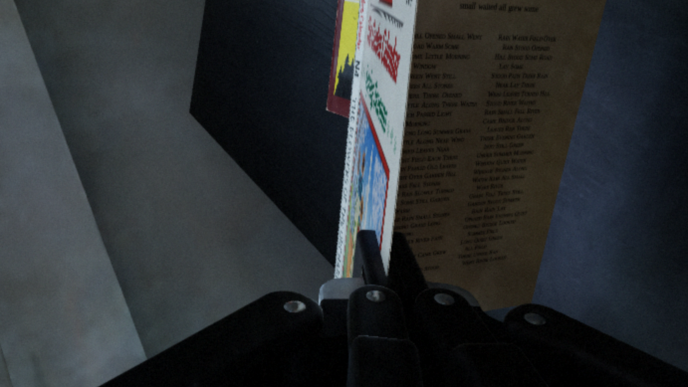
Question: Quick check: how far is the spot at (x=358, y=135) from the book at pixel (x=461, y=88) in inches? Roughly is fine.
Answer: Just about 3 inches.

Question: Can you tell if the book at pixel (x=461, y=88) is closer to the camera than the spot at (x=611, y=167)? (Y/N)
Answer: Y

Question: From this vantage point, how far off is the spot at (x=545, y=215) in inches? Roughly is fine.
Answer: I'd estimate 13 inches.

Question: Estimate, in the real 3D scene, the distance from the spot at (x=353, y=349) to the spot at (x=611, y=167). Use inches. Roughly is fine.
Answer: approx 12 inches

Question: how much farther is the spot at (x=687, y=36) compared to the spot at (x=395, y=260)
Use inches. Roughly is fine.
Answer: Something like 7 inches.

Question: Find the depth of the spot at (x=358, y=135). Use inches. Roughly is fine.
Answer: 9 inches, roughly.

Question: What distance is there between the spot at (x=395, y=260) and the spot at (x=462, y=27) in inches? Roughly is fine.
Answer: Roughly 6 inches in a straight line.

